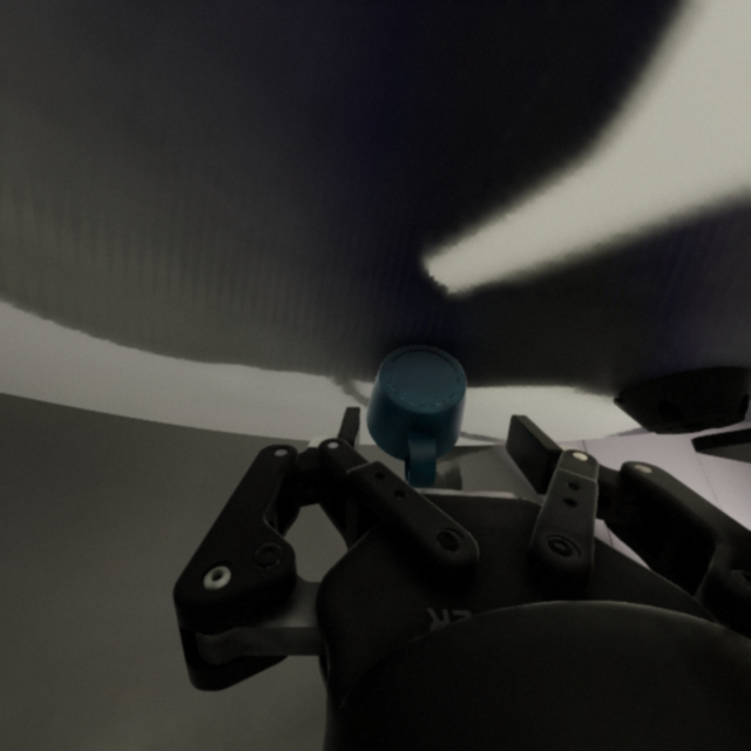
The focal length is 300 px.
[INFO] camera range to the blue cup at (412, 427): 14.7 cm
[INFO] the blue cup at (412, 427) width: 5.2 cm
